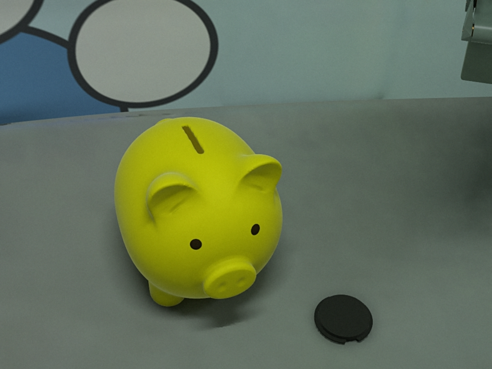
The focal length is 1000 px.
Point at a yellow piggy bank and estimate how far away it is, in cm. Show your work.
Pixel: (180, 187)
Endpoints: (197, 117), (199, 298)
Apparent size = √((199 − 197)² + (298 − 117)²) = 181 px
Real size ≈ 10.1 cm
Depth = focal length × real size / apparent size = 1000 × 10.1 / 181 = 55.8 cm
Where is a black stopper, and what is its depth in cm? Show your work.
Pixel: (343, 321)
Endpoints: (314, 319), (372, 319)
Apparent size = 372 − 314 = 58 px
Real size ≈ 3.5 cm
Depth = focal length × real size / apparent size = 1000 × 3.5 / 58 = 60.3 cm
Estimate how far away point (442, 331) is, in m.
0.589
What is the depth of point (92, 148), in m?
0.668
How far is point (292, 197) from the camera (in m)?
0.653
